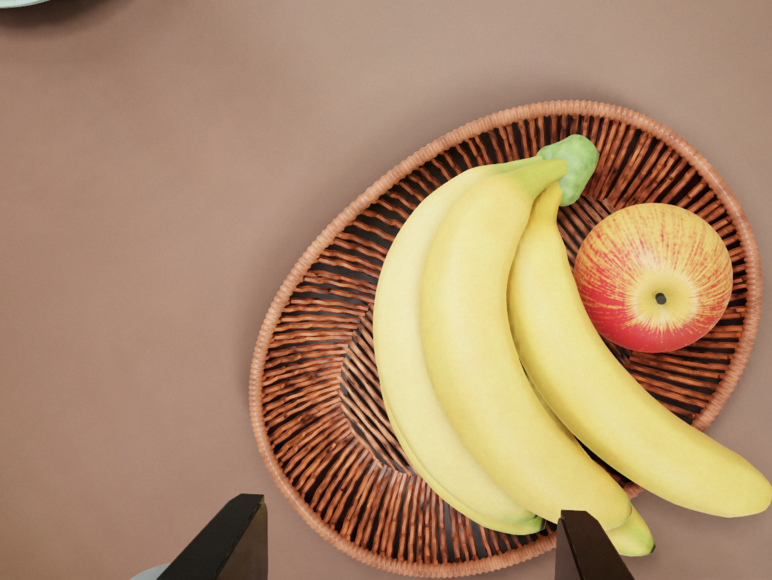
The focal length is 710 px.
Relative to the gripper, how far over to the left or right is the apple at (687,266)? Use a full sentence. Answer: Measured sideways from the fingers, the position of the apple is 113 millimetres to the right.
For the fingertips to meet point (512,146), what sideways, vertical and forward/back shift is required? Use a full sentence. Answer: The TCP reaches point (512,146) after a tool-frame translation of 40 millimetres to the right, 99 millimetres up and 233 millimetres forward.
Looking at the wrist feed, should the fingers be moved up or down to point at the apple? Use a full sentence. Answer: In the camera picture, the jaws need to travel toward the apple by going up.
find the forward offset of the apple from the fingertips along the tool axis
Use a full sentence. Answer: To be level with the apple, the gripper must still advance 175 millimetres.
